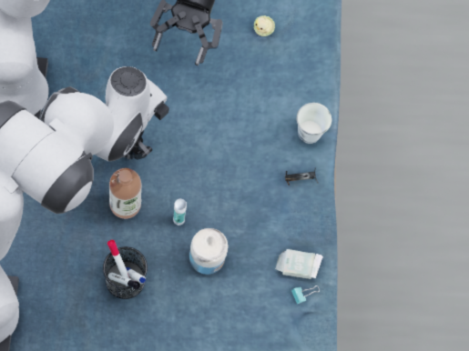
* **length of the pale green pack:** 0.09 metres
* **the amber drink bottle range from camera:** 2.77 metres
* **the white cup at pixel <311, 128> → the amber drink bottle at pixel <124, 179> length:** 0.48 metres
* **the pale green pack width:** 0.05 metres
